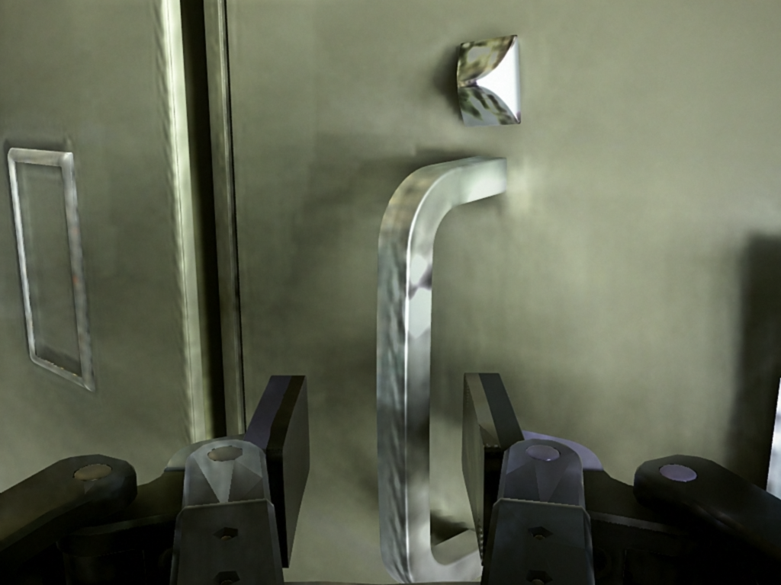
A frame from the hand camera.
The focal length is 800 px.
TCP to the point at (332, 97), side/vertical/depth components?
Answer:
left by 0.5 in, up by 2.6 in, forward by 1.8 in
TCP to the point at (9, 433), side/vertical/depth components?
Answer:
left by 6.8 in, down by 3.3 in, forward by 7.2 in
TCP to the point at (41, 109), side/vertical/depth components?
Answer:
left by 4.9 in, up by 2.4 in, forward by 5.4 in
